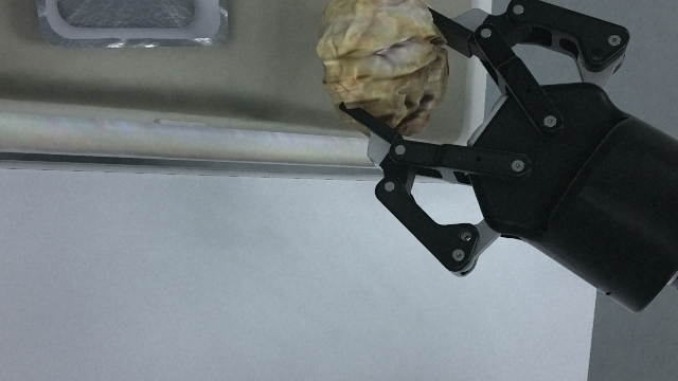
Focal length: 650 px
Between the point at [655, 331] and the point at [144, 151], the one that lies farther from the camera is the point at [655, 331].
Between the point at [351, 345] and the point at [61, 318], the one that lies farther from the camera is the point at [351, 345].
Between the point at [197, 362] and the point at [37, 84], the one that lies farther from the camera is the point at [37, 84].
